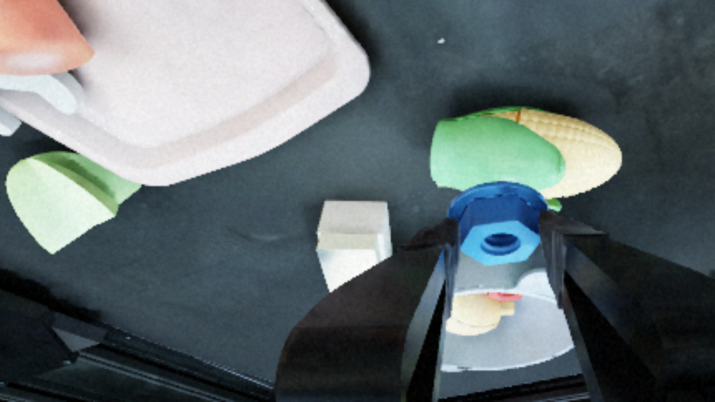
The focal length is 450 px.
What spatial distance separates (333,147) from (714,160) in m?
0.20

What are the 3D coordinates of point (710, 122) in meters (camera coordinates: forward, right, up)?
(0.179, 0.170, 0.037)

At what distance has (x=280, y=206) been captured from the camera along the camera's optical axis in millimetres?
281

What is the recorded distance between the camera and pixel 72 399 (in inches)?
23.61

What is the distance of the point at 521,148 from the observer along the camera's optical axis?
0.16 metres

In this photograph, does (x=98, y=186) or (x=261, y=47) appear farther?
(x=98, y=186)

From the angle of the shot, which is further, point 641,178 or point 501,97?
point 641,178

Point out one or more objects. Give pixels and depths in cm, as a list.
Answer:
- blue toy (507, 216): 13.0 cm
- light green toy vegetable (90, 195): 24.9 cm

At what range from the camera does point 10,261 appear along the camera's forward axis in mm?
369

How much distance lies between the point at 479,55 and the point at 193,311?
0.32 m

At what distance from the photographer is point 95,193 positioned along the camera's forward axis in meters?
0.25

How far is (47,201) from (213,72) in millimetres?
108

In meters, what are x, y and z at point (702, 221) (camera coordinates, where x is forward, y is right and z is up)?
(0.238, 0.213, -0.015)

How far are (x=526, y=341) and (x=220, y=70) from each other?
26.1 centimetres

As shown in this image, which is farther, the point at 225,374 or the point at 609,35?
the point at 225,374

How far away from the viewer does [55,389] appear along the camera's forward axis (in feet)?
1.92

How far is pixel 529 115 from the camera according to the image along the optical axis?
17.2 cm

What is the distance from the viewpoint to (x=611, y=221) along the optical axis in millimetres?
250
